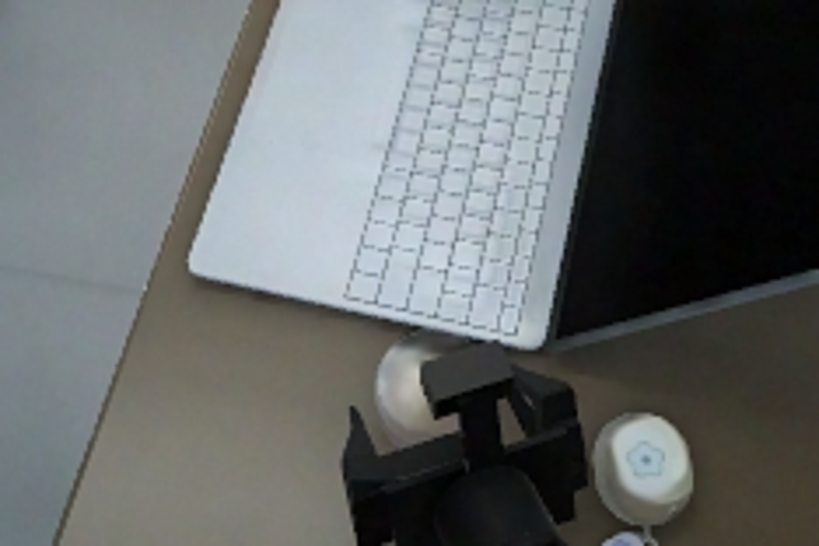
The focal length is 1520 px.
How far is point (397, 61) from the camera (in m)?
1.07
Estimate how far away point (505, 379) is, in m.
0.76
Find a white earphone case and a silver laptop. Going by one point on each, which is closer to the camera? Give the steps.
White earphone case: pixel (652, 481), depth ≈ 88.2 cm
Silver laptop: pixel (568, 201), depth ≈ 100.4 cm
Compare the depths: 88.2 < 100.4
Answer: white earphone case
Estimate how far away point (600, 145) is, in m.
1.01
